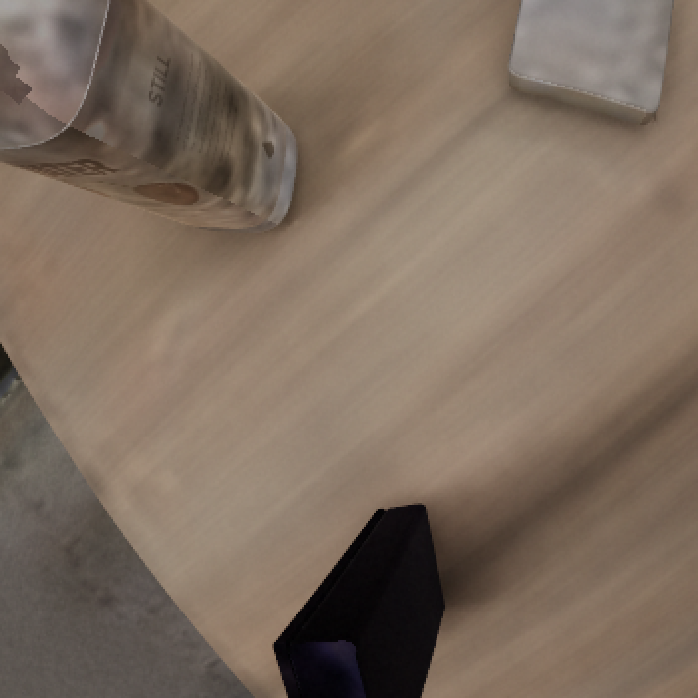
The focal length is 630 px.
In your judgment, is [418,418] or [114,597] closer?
[418,418]

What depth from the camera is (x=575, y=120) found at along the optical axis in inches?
10.28

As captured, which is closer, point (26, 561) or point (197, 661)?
point (197, 661)

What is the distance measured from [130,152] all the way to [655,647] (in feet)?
1.01

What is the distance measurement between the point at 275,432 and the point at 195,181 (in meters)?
0.14

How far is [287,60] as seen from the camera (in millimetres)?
295

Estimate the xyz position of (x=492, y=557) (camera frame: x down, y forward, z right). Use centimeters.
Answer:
(9.8, 27.8, 6.7)

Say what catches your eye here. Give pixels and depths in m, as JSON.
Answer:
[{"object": "white rectangular block", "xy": [589, 32], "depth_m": 0.236}, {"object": "bottle", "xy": [50, 34], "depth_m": 0.127}, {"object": "black eraser", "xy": [394, 595], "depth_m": 0.200}]

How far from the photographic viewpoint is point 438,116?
0.909 feet

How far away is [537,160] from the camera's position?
10.49 inches

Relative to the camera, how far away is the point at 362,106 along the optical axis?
28.6 centimetres

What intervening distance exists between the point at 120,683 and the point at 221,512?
787mm

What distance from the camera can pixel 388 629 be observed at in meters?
0.18

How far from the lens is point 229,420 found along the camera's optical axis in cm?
30.9

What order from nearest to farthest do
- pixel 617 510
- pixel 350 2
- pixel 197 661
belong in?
pixel 617 510, pixel 350 2, pixel 197 661

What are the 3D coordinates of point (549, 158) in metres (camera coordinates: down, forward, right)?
(-0.087, 0.265, 0.090)

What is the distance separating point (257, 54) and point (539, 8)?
0.470ft

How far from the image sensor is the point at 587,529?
0.874ft
